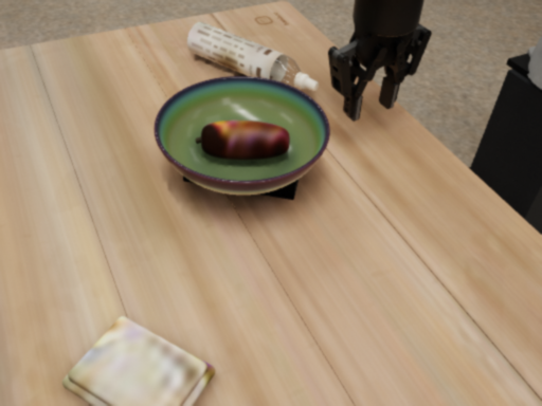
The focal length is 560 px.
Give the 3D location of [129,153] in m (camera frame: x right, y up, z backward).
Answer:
(-0.179, 0.062, -0.710)

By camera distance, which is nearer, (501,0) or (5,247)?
(5,247)

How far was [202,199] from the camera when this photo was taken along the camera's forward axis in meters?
0.657

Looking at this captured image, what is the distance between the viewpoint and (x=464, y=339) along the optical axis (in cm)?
53.6

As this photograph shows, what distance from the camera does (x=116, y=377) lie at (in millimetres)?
472

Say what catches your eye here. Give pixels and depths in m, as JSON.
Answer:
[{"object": "cream rectangular slab", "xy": [137, 369], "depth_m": 0.478}, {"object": "white patterned container", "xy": [271, 59], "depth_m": 0.800}]

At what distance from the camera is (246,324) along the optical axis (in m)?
0.538

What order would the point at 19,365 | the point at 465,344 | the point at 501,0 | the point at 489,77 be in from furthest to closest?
the point at 501,0
the point at 489,77
the point at 465,344
the point at 19,365

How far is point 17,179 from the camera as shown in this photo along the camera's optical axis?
667 millimetres

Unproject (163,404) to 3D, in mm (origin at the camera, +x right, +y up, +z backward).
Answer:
(-88, -164, -457)

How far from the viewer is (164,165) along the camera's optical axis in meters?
0.697

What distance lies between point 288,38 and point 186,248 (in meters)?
0.484

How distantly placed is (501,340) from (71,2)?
6.246 feet

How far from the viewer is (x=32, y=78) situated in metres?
0.820

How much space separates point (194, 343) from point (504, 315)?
307 millimetres

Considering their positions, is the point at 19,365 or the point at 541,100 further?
the point at 541,100

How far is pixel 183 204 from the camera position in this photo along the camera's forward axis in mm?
649

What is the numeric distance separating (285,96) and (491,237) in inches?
11.62
